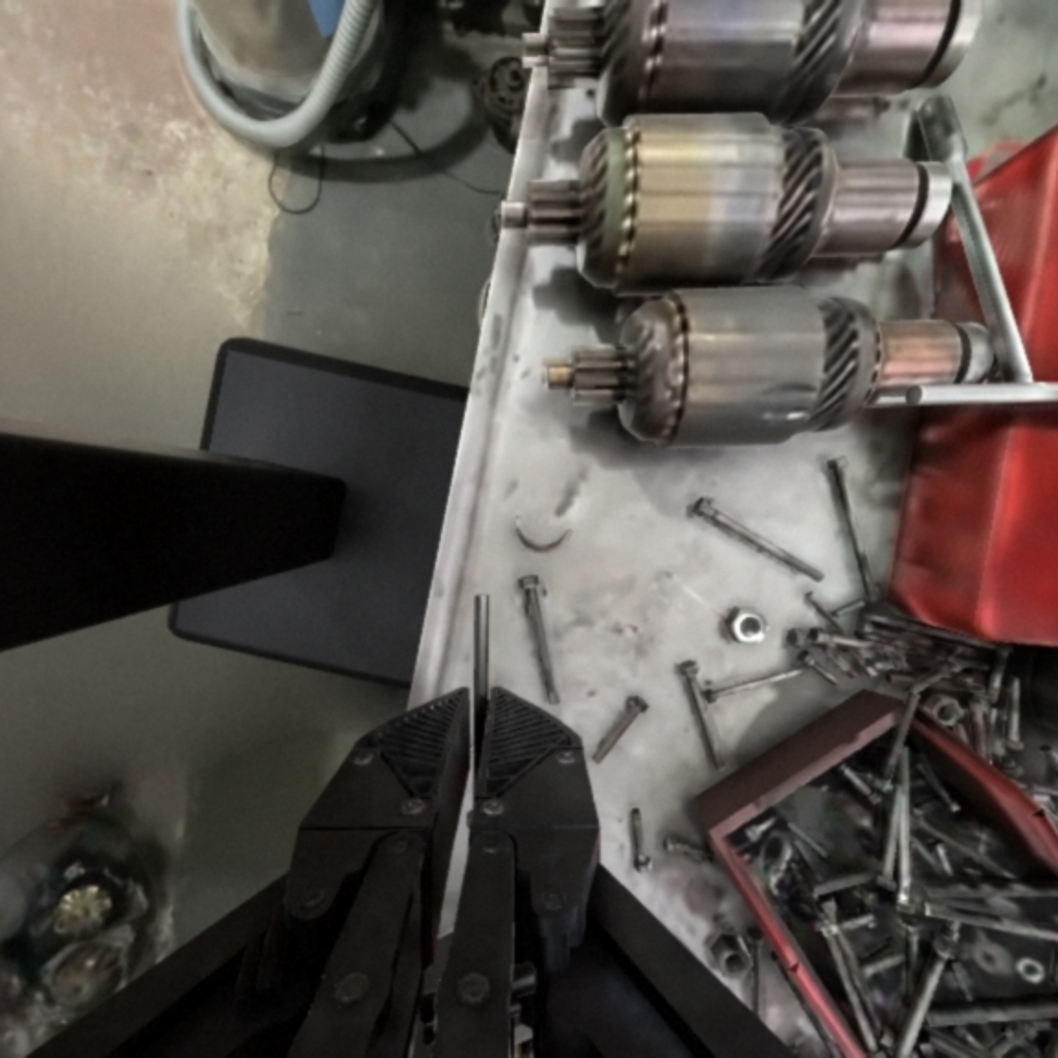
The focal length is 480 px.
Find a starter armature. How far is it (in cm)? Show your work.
Pixel: (673, 186)
Edges: (501, 207), (949, 199)
Apparent size = √((949 − 501)² + (207 − 199)²) = 448 px
Actual size ≈ 16.1 cm
Depth = focal length × actual size ÷ apparent size = 480 × 16.1 ÷ 448 = 17.3 cm
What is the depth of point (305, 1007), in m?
0.067
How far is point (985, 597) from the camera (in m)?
0.178
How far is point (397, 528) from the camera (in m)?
0.863
